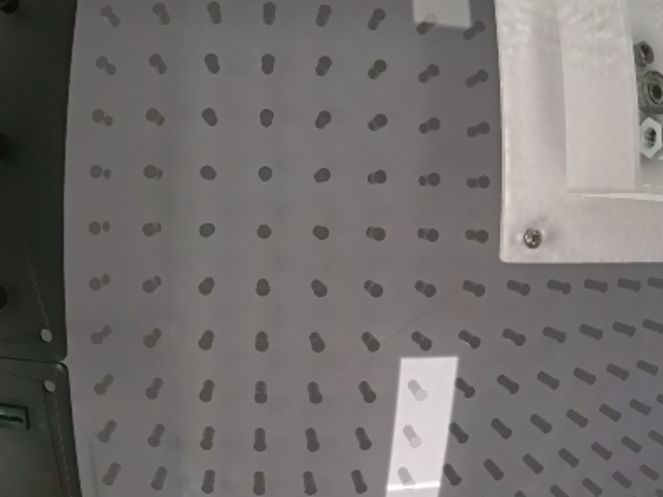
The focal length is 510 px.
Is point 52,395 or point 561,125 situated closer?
point 52,395

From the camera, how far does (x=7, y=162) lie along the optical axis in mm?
193

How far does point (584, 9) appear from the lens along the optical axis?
7.82 inches

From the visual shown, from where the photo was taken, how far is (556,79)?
224mm

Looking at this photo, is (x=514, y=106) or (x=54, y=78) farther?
(x=514, y=106)

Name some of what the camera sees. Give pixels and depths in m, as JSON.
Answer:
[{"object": "white box", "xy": [564, 51], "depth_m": 0.221}, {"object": "black plate", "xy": [29, 418], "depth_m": 0.203}]

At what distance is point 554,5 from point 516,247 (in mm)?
124

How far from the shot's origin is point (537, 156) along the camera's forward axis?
0.226 metres

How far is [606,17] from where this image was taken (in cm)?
18.4

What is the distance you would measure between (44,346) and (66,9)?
157 mm

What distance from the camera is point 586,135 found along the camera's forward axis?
210 millimetres

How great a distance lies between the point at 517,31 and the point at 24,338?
275 mm

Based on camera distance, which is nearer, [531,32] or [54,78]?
[54,78]

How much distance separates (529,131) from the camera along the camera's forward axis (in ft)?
0.736

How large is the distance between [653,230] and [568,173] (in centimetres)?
6.8

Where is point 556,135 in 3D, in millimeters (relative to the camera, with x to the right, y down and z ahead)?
(110, -53, 226)

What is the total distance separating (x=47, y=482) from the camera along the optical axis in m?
0.207

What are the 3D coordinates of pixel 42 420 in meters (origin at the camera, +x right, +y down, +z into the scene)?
(-0.135, 0.084, 0.204)
